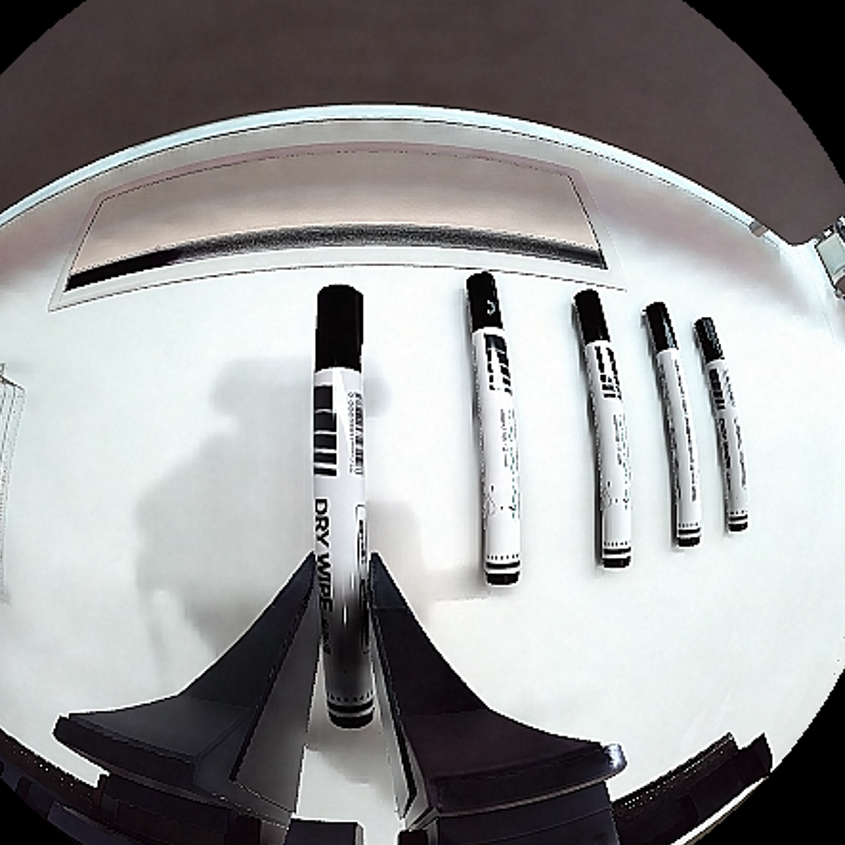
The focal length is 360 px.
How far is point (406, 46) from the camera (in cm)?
13.4
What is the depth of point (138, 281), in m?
0.170
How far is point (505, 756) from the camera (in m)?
0.030
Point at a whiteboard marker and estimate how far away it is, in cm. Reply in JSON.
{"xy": [335, 402], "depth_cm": 10.2}
